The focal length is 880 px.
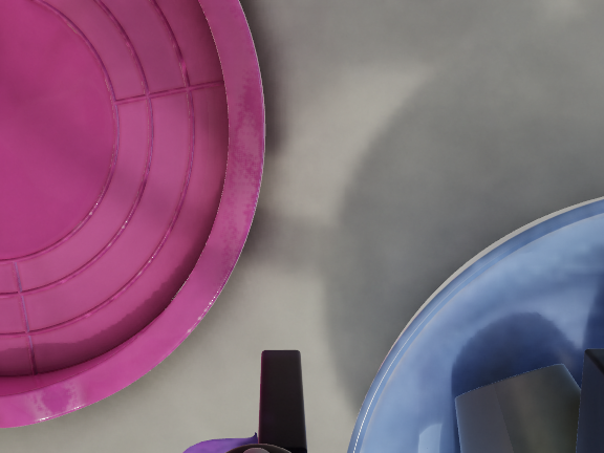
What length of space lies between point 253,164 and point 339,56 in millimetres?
41

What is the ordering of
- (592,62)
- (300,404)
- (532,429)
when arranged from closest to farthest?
(300,404), (532,429), (592,62)

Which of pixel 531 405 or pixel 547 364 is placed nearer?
pixel 531 405

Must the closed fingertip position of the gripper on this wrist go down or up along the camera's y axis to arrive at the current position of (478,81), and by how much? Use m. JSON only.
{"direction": "up", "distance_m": 0.072}

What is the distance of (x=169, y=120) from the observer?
25.7 cm

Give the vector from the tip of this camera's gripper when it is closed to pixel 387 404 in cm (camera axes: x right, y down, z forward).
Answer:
(-0.5, 1.3, 5.0)

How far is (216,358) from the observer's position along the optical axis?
0.881 feet

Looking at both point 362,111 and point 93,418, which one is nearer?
point 362,111

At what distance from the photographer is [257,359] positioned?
0.877 feet

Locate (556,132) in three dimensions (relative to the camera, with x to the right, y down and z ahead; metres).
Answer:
(0.071, -0.026, 0.249)

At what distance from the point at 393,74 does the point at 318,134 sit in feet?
0.090

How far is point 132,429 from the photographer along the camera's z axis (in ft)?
0.902

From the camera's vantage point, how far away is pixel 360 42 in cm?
25.1

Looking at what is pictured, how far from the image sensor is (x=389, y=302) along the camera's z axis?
0.855 feet

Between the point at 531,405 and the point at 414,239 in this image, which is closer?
the point at 531,405

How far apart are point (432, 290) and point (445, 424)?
0.038m

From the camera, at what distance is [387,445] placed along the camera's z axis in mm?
225

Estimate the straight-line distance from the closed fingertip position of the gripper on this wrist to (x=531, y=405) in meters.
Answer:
0.063

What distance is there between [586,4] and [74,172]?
0.154m

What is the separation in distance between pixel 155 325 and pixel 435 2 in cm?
12.1

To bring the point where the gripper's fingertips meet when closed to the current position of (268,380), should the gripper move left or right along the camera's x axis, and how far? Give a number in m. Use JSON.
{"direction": "left", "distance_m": 0.032}

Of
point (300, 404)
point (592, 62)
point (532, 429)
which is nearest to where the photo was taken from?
point (300, 404)

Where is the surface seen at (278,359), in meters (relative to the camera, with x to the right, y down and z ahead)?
(-0.004, 0.024, 0.157)

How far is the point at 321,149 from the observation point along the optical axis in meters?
0.256

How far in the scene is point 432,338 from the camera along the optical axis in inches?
8.95

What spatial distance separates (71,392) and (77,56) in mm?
99

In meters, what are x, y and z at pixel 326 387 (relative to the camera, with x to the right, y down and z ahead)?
(0.007, 0.049, 0.266)
